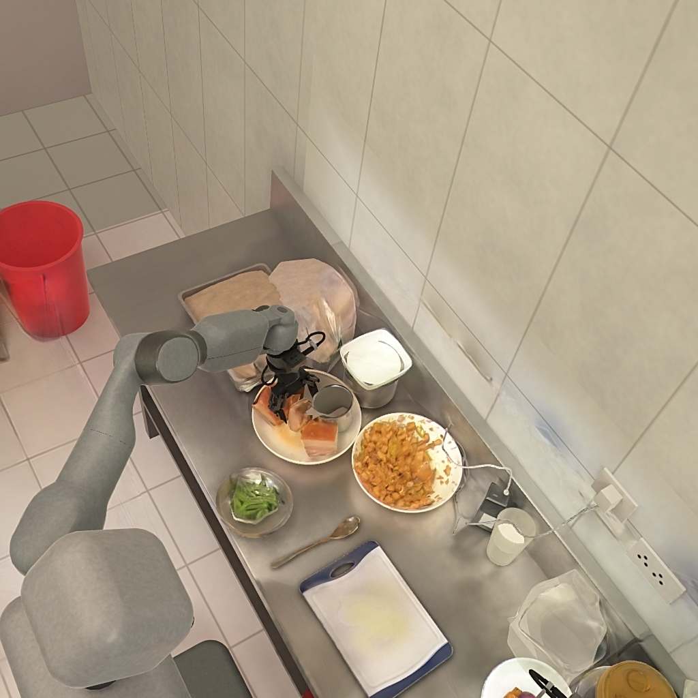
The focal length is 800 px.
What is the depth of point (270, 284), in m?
2.079
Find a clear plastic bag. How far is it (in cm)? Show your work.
Position in the image: (570, 646)
Edges: (523, 669), (594, 590)
Size in pixels = √((594 − 523)² + (669 − 590)²) = 106 px
Actual size ≈ 21.6 cm
Distance = focal length × actual size ÷ size in pixels = 800 × 21.6 ÷ 106 = 163.0 cm
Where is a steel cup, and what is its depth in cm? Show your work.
Position in the image: (322, 401)
Edges: (318, 389), (352, 419)
Size in pixels = √((352 − 318)² + (419 − 389)²) = 45 px
Actual size ≈ 10.8 cm
Distance = focal length × actual size ÷ size in pixels = 800 × 10.8 ÷ 45 = 192.0 cm
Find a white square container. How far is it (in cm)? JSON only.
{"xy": [375, 365], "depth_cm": 198.0}
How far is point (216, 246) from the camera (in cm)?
227.4
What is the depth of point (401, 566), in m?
1.765
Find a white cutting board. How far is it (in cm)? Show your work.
Position in the image: (380, 628)
Edges: (336, 561), (416, 681)
Size in pixels = √((416 − 336)² + (681 − 561)²) = 144 px
Actual size ≈ 29.4 cm
Distance = focal length × actual size ÷ size in pixels = 800 × 29.4 ÷ 144 = 163.3 cm
